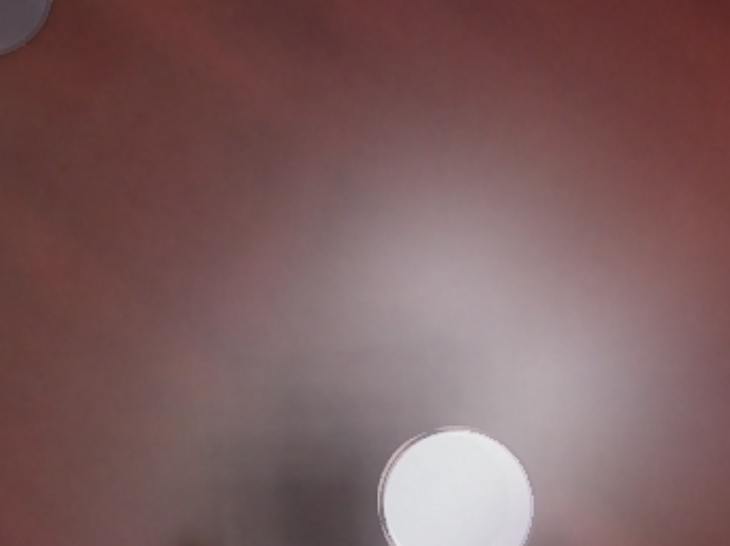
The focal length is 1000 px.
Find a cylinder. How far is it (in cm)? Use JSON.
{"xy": [458, 490], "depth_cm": 15.8}
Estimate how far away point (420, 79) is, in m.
0.19
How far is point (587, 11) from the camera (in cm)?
19.6
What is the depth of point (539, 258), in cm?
18.9
